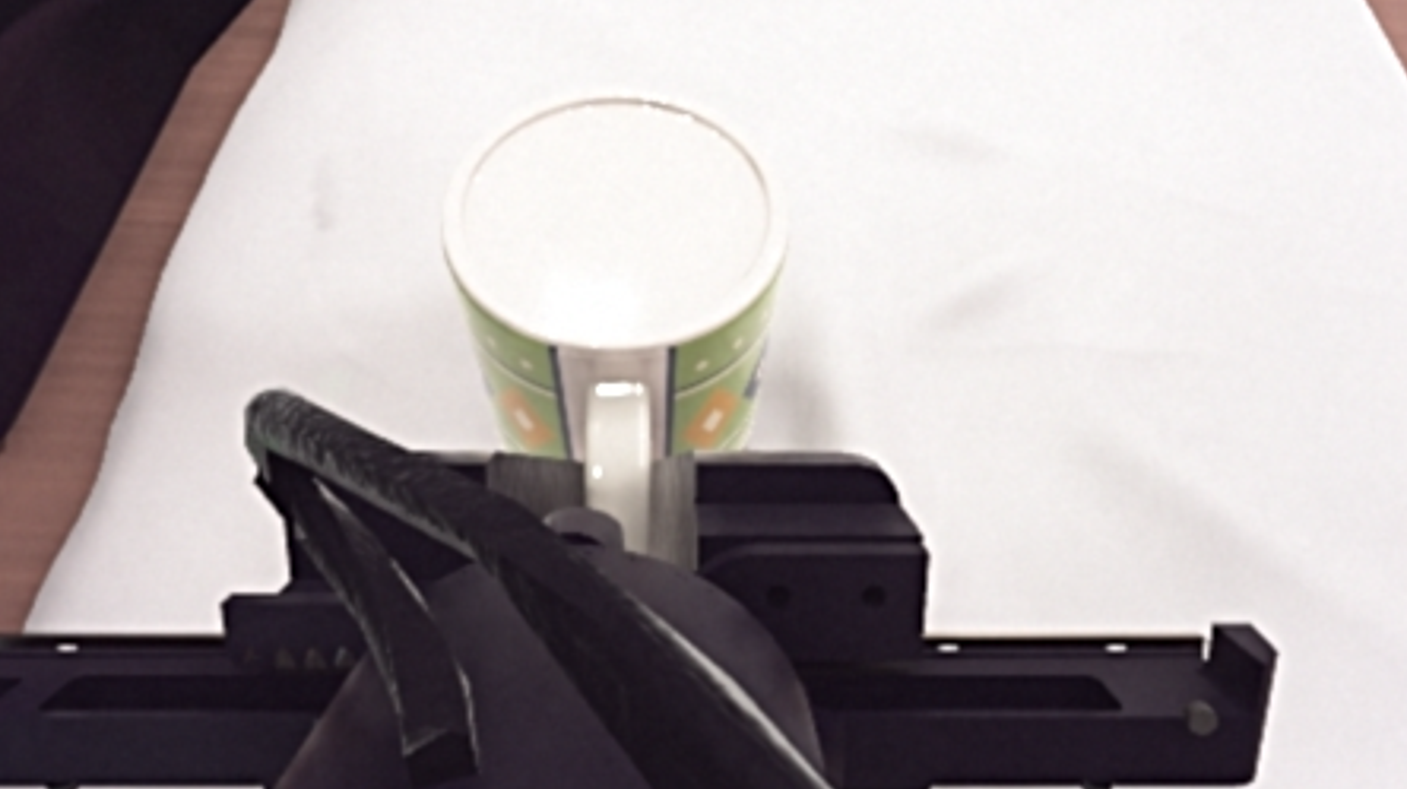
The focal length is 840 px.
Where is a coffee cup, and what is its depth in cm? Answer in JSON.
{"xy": [667, 315], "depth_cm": 17.2}
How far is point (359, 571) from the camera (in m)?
0.07
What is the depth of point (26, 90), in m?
0.29
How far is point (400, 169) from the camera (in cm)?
32.2
